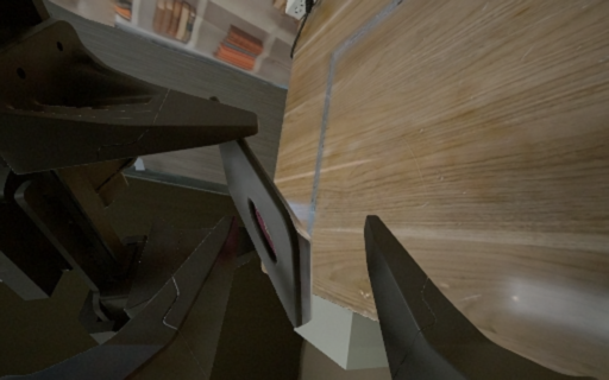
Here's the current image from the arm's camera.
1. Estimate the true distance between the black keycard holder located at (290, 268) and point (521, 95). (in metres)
0.30 metres.
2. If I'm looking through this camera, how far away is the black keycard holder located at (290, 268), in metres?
0.10 metres.
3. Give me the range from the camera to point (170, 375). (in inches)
3 inches.
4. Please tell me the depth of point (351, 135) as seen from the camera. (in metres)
0.53 metres.
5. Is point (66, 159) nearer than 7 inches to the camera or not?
Yes.
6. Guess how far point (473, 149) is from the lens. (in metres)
0.32 metres.
